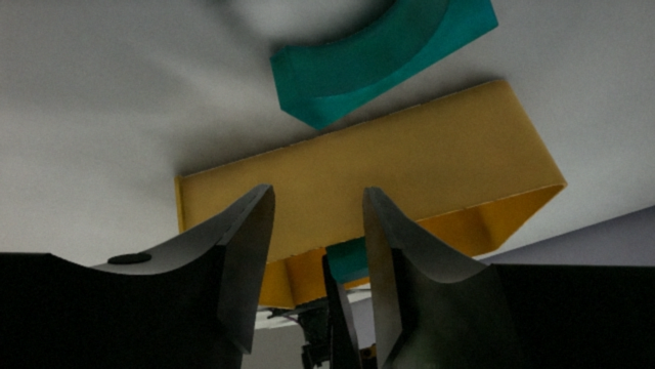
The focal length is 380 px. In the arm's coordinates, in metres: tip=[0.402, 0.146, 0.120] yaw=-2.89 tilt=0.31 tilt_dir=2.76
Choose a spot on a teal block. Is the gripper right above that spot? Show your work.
Teal block: pixel (320, 74)
Going straight down, the gripper lands at: (296, 80)
Offset right in the picture ≈ 0.008 m
Offset up in the picture ≈ 0.020 m
Picture right, in the arm's axes = (cos(yaw), sin(yaw)) = (cos(-2.89), sin(-2.89)) = (-0.969, -0.249)
Picture up, in the arm's axes = (-sin(yaw), cos(yaw)) = (0.249, -0.969)
Move = offset right * picture right + offset up * picture up = 0.008 * (-0.969, -0.249) + 0.020 * (0.249, -0.969) = (-0.003, -0.021) m
New position = tip + move = (0.402, 0.146) + (-0.003, -0.021) = (0.399, 0.125) m
Length of the move = sqrt((-0.003)^2 + (-0.021)^2) = 0.021 m
Lined up (within 0.02 m)? 0.021 >= 0.02, so no
